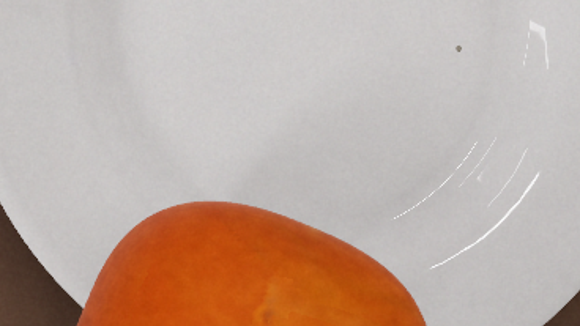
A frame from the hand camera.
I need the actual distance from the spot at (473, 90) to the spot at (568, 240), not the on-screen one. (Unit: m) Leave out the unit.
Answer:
0.057
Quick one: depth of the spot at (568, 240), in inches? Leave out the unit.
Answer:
10.7
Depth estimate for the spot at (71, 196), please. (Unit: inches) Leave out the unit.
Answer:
8.7
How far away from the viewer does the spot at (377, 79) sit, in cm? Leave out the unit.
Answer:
27.2
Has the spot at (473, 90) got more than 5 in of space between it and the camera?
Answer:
yes
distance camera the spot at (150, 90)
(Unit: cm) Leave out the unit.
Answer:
24.7
